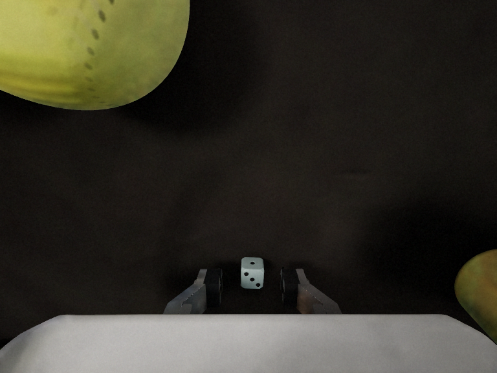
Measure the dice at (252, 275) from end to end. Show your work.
True span ≈ 2.1 cm
Endpoints: (252, 257), (252, 288)
Span in the image = 288 - 257 = 31 px
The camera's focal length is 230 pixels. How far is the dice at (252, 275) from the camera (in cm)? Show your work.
Distance from the camera = focal length * true span / span in the image = 230 * 2.1 / 31 = 15.6 cm
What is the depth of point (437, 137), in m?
0.144
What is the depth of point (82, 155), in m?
0.148
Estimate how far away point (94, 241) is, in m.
0.165
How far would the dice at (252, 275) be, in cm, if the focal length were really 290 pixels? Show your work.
Distance from the camera = focal length * true span / span in the image = 290 * 2.1 / 31 = 19.6 cm
